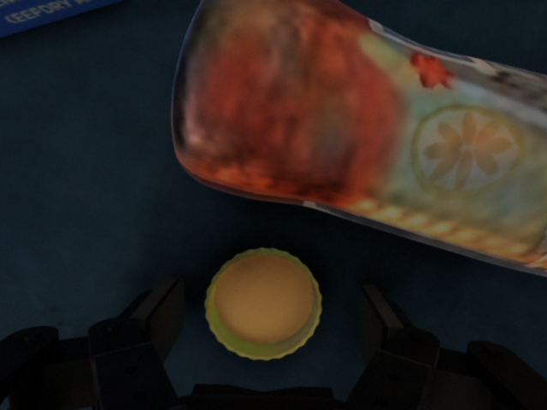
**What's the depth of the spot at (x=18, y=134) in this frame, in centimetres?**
The spot at (x=18, y=134) has a depth from the camera of 14.7 cm.

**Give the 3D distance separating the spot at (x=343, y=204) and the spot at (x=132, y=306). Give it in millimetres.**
Measured point to point, the spot at (x=343, y=204) and the spot at (x=132, y=306) are 81 mm apart.

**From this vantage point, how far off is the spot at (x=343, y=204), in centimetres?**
In camera coordinates, the spot at (x=343, y=204) has a depth of 10.1 cm.

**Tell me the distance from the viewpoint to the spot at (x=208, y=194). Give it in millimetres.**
The range from the camera to the spot at (x=208, y=194) is 150 mm.

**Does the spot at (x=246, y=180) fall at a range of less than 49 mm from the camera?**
Nope.

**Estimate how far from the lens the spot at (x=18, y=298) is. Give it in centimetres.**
Seen from the camera, the spot at (x=18, y=298) lies at a depth of 15.8 cm.

